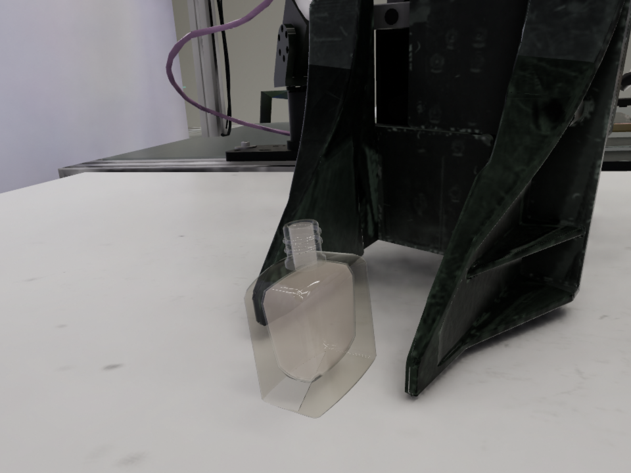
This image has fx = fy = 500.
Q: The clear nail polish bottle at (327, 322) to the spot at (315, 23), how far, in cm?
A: 11.8cm
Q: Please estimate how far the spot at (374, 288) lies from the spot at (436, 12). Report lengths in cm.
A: 10.3cm
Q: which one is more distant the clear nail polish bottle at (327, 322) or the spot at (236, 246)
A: the spot at (236, 246)
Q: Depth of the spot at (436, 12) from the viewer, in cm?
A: 17.3cm
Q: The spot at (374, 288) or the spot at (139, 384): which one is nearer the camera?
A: the spot at (139, 384)
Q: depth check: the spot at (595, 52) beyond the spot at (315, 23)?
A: no
